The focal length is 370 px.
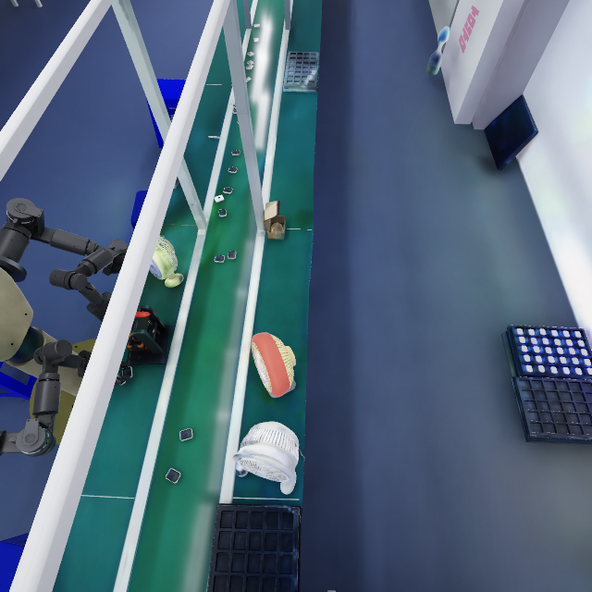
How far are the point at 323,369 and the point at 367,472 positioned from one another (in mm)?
624

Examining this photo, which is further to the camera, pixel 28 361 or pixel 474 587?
pixel 474 587

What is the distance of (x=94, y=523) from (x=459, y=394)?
6.391ft

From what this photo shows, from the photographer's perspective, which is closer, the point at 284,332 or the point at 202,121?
the point at 284,332

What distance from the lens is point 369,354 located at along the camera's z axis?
2.344 meters

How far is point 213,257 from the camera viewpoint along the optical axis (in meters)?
1.822

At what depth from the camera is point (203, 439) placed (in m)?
1.405

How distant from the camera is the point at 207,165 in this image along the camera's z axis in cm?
214.3

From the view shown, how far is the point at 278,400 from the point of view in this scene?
4.843 ft

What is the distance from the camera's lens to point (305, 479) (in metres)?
1.997

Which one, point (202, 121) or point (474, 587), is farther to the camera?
point (202, 121)

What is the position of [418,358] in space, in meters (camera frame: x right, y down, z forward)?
(0.782, 0.398, 2.330)

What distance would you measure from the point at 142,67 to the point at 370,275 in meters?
1.877

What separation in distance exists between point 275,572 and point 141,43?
1.727 m

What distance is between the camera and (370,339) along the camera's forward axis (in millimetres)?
2397

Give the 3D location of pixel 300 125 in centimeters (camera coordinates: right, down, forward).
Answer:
(2.6, -108.2, 231.4)

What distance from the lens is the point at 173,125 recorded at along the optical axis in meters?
0.677

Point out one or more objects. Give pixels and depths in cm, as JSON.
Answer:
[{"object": "brown container", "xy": [277, 224], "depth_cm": 184.5}, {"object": "coral desk fan", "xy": [270, 350], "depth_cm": 130.5}, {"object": "white desk fan", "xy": [260, 455], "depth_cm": 114.8}, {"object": "green conveyor belt", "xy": [222, 296], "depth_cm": 171.3}]
